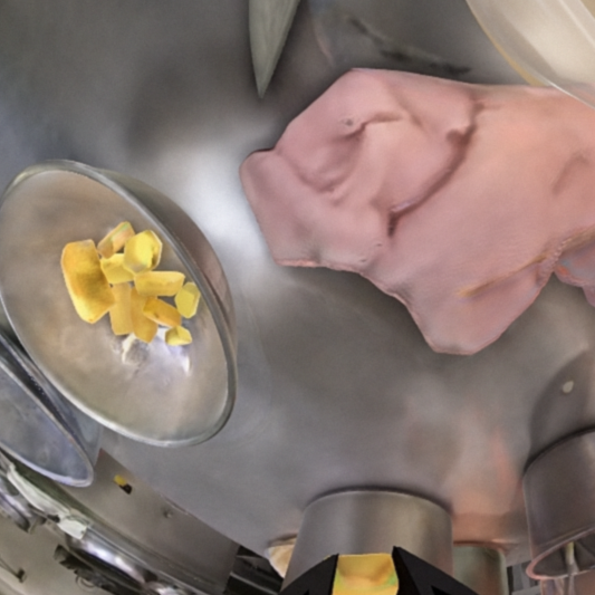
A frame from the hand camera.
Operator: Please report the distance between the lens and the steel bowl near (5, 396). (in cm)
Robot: 29.4 centimetres
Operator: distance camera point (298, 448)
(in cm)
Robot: 26.7 centimetres
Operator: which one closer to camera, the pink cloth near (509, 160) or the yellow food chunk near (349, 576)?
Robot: the yellow food chunk
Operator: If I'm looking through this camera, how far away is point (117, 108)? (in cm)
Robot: 16.5 centimetres
